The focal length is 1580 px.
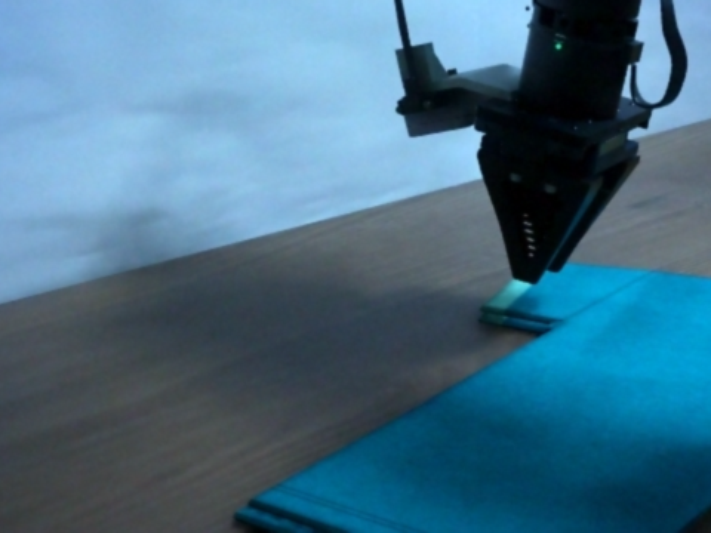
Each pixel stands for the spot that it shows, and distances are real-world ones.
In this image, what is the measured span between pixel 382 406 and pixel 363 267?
235 millimetres

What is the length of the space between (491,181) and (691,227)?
31.0cm

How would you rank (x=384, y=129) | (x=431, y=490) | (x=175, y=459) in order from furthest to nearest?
1. (x=384, y=129)
2. (x=175, y=459)
3. (x=431, y=490)

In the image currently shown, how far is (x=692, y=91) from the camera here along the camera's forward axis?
4.807ft

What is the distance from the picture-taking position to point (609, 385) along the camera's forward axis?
807mm

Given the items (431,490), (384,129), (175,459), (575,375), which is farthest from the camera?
(384,129)

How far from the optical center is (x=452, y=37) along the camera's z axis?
1201 millimetres

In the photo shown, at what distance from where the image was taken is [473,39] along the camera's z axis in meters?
1.219

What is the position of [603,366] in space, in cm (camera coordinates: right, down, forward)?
(13.2, 5.3, 83.4)

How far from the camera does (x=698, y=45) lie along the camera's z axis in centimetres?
145.5

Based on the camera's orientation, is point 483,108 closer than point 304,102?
Yes

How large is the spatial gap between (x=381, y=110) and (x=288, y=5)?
127 millimetres

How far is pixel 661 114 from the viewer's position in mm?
1436

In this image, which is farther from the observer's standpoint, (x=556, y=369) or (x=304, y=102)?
(x=304, y=102)

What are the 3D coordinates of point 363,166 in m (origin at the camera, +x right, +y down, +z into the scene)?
(0.006, -0.074, 1.162)

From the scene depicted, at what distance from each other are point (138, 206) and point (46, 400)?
23.7 cm

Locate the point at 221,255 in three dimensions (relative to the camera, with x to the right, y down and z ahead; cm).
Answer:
(-8.9, -0.7, 104.8)

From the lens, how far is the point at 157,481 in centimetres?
71.6

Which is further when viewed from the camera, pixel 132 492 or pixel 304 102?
pixel 304 102

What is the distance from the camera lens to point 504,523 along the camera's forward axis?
659mm

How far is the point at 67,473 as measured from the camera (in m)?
0.724

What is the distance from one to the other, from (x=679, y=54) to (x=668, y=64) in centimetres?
63.0

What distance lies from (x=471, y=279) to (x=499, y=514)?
0.353 meters
